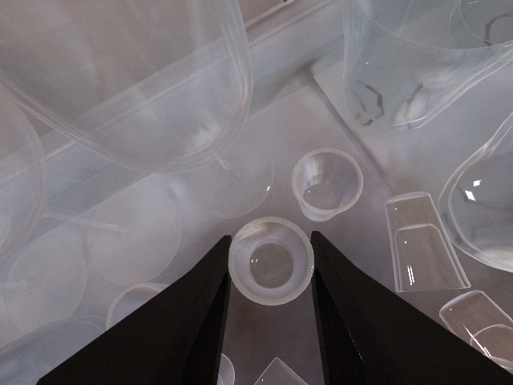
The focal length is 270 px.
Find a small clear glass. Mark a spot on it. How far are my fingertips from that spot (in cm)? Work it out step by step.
Where the fingertips would meet: pixel (270, 244), depth ≈ 11.5 cm
Small clear glass: pixel (267, 255), depth ≈ 13.8 cm
Ahead = object depth − fingertip depth = 13.8 − 11.5 = 2.3 cm
Right of the fingertips ≈ -0.1 cm
Down from the fingertips ≈ 1.0 cm
Total distance = √(ahead² + right² + down²) = √(2.3² + (-0.1)² + 1.0²) = 2.5 cm
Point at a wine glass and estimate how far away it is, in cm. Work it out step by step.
Location: (54, 283)
Edge pixels: (4, 296), (86, 267)
Span in pixels = √((86 − 4)² + (296 − 267)²) = 87 px
Physical span ≈ 6.4 cm
Distance = focal length × physical span ÷ span in pixels = 270 × 6.4 ÷ 87 = 19.9 cm
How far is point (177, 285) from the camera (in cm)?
7.2
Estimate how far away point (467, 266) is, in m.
0.16
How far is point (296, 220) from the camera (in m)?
0.18
